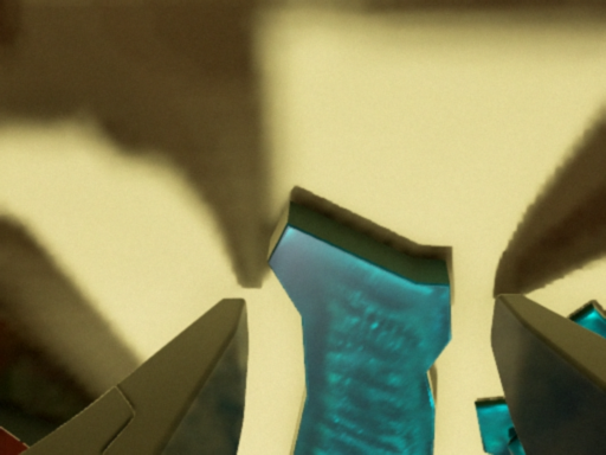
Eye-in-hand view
[request] Work out how far the teal ribbed block located at <337, 288> is from the camera's viewpoint.
[reply] It's 108 millimetres away.
[request] please estimate depth for pixel <311, 69>
[reply] Maybe 91 millimetres.
[request] Tell which is farther away: pixel <591, 194> or pixel <367, 376>.
[reply] pixel <367, 376>
[request] Pixel <111, 98> — depth?
[reply] Roughly 95 millimetres.
[request] How far is pixel <11, 280> from where the picture was taken?
[reply] Maybe 120 millimetres.
[request] Quick sanity check: pixel <239, 300> more than 80 millimetres out from the camera? Reply YES or NO.
[reply] YES
[request] distance from camera to pixel <436, 292>?
[reply] 107 millimetres, roughly.
[request] How far from pixel <436, 292> is pixel <311, 69>?
[reply] I get 43 millimetres.
